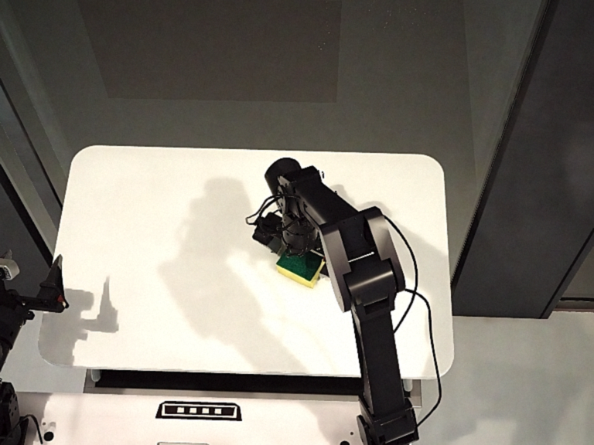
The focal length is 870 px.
(1) i need the depth for the spot at pixel (336, 239)
Answer in cm. No need to be exact. Number only.
Solution: 111
(2) Relative to the camera, is the spot at pixel (51, 309) nearer than the spot at pixel (421, 247)? Return a boolean.
Solution: true
(3) Determine whether the spot at pixel (363, 250) is positioned farther from the camera than the spot at pixel (85, 271). Return a boolean.
Solution: false
